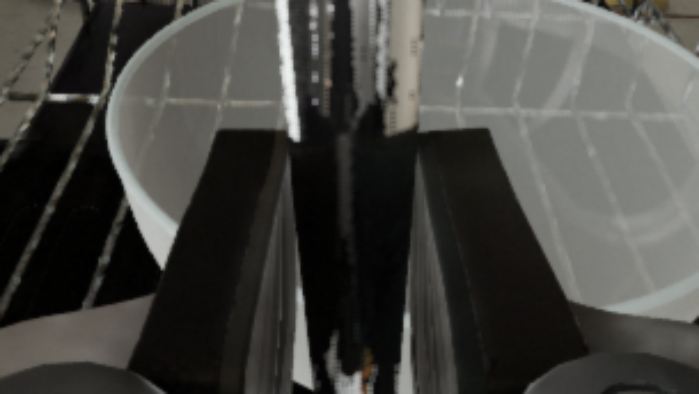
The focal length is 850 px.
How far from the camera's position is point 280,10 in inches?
2.69

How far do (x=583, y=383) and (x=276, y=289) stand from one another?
28 millimetres

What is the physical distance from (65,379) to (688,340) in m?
0.036

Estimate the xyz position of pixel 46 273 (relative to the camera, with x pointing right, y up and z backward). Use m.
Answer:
(-0.108, -0.027, -0.306)

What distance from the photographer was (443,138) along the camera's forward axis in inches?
2.91

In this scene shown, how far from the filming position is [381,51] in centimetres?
6.8

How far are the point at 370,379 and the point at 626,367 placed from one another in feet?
0.131

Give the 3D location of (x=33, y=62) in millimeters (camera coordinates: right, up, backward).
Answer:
(-203, 86, -544)

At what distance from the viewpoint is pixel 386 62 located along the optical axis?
0.069 metres

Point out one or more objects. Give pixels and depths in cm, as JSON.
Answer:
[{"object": "dish rack", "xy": [14, 255], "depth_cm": 31.2}]

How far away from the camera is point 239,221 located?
0.060 m

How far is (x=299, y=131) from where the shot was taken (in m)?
0.070

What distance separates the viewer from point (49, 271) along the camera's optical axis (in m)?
0.306

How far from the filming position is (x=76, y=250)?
31.5 cm
